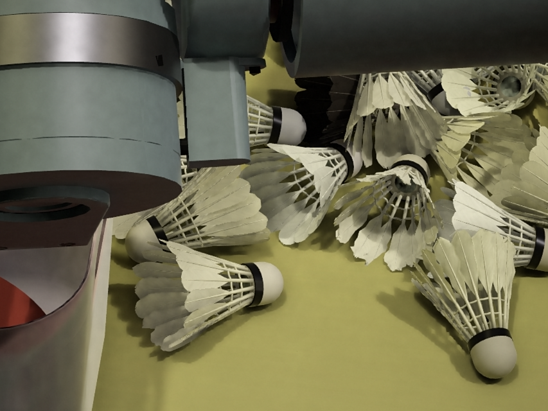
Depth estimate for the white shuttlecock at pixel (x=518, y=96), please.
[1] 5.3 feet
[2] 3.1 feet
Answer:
1
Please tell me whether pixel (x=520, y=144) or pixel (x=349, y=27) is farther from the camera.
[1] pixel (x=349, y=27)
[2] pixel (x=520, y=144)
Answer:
2
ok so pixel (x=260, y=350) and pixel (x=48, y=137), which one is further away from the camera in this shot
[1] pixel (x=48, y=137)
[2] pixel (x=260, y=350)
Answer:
2
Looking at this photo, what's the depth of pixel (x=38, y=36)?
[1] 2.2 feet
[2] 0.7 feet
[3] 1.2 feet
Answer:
1
